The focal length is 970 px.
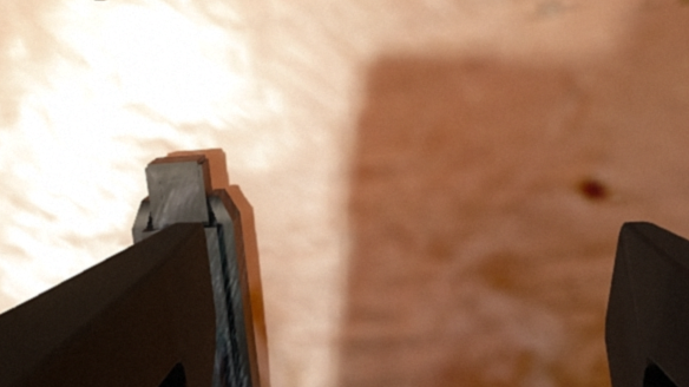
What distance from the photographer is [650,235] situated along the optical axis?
0.09 metres

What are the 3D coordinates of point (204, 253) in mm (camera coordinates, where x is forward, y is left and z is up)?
(95, 14, -6)

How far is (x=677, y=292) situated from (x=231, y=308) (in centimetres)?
8.6

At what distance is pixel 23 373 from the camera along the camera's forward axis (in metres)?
0.05

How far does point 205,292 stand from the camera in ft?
0.31

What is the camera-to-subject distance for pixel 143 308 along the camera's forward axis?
0.237ft

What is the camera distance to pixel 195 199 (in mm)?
144

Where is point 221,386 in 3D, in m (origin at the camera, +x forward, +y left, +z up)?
(0.145, 0.018, -0.029)

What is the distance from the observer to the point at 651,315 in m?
0.08

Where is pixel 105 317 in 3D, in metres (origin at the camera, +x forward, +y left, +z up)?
(0.064, 0.016, -0.008)

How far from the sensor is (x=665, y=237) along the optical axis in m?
0.08

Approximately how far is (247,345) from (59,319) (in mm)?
88

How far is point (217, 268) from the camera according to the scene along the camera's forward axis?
0.14 metres

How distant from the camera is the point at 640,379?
0.09 meters
